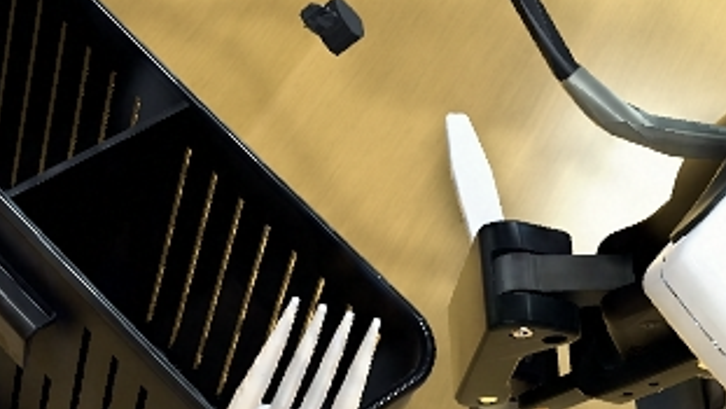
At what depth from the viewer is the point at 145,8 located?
0.662 m

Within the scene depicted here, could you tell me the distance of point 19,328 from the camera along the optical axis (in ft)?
1.514

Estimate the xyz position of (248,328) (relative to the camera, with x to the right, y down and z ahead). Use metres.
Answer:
(-0.030, 0.032, 0.515)

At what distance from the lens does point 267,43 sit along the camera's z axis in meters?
0.663

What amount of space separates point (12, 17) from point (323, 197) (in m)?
0.129

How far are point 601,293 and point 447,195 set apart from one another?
0.184 metres

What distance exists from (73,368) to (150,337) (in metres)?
0.086

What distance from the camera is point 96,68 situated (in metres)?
0.514

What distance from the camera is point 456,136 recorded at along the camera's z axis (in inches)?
25.47

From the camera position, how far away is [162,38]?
65.5 centimetres

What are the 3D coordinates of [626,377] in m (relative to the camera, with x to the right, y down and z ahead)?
(0.065, 0.042, 0.477)

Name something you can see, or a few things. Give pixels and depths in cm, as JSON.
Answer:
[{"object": "white fork", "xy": [479, 188], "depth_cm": 63.1}]

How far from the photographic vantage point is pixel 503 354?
46.4cm

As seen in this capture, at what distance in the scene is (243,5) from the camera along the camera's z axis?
67.2cm
